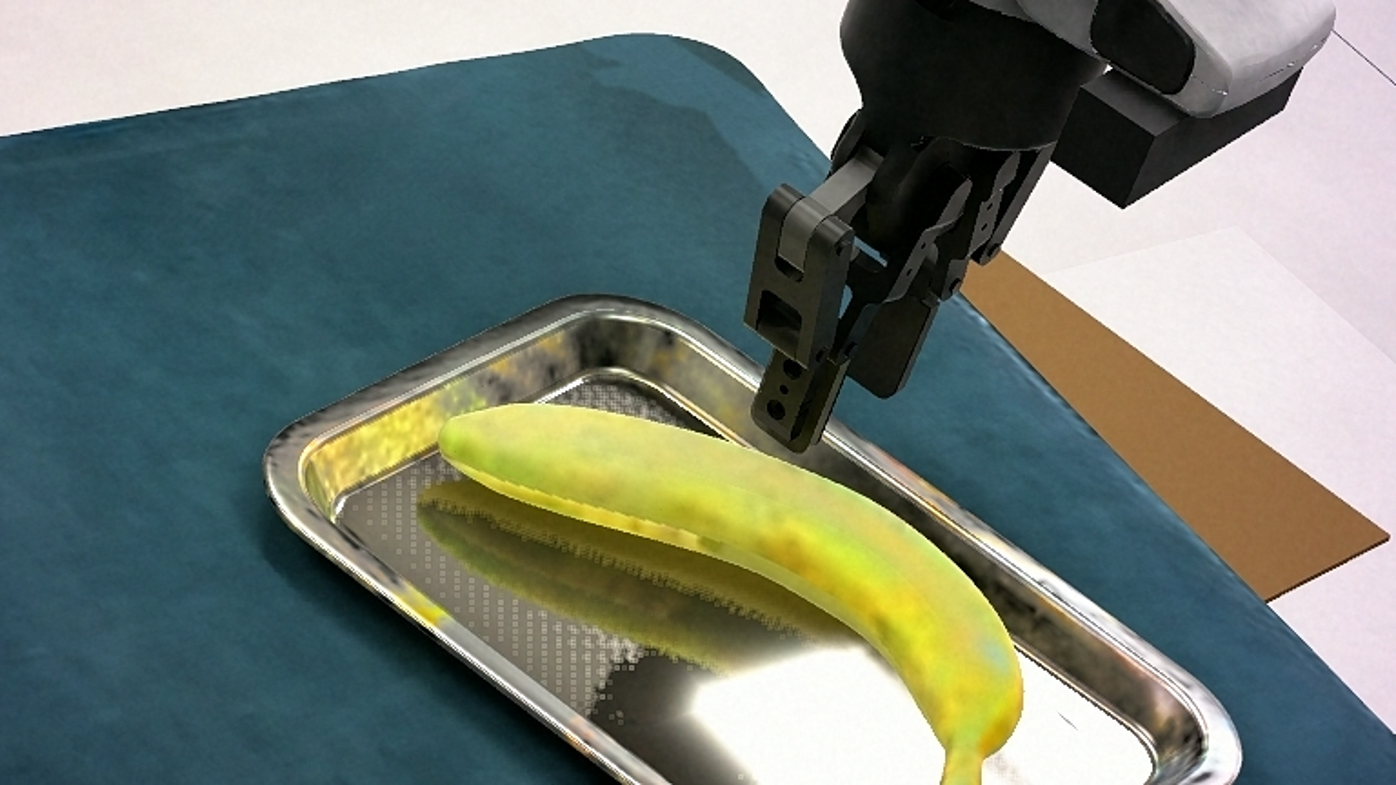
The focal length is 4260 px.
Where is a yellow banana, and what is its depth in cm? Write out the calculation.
Position in the image: (564, 444)
Opposite edges: (540, 403), (1021, 717)
Apparent span = sqrt((1021 - 540)^2 + (717 - 403)^2) = 574 px
Physical span: about 16.6 cm
Depth = focal length * physical span / apparent span = 4260 * 16.6 / 574 = 123.2 cm
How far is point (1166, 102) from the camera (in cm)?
114.4
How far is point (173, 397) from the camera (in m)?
1.24
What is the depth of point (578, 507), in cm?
122.8
